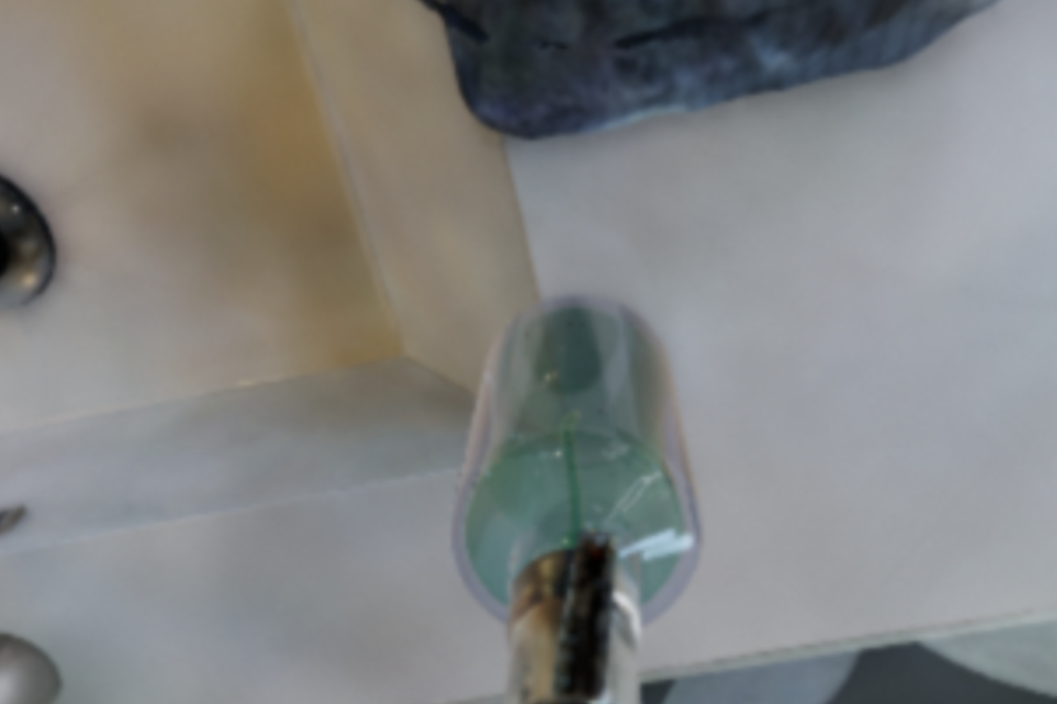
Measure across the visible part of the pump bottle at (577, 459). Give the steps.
True size: about 6.1 cm
Opposite edges: (466, 456), (689, 462)
Size in the image = sqrt((689 - 466)^2 + (462 - 456)^2) = 223 px
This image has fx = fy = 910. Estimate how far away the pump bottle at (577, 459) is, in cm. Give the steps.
Depth = focal length * true size / size in the image = 910 * 6.1 / 223 = 24.9 cm
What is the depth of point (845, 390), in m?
0.348
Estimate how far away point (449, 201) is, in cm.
35.6
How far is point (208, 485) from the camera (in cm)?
39.6
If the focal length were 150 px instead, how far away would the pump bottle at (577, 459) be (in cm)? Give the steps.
Depth = focal length * true size / size in the image = 150 * 6.1 / 223 = 4.1 cm
